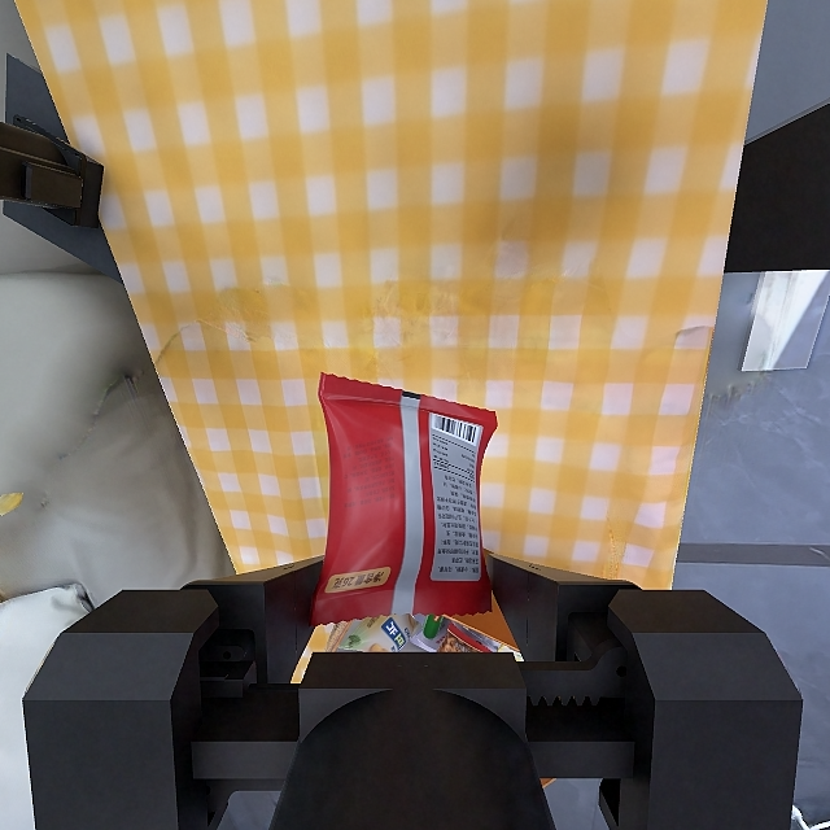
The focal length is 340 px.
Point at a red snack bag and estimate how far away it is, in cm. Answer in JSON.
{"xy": [411, 441], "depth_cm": 15.1}
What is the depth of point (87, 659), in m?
0.081
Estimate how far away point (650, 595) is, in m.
0.100
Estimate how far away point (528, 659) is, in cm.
12.8
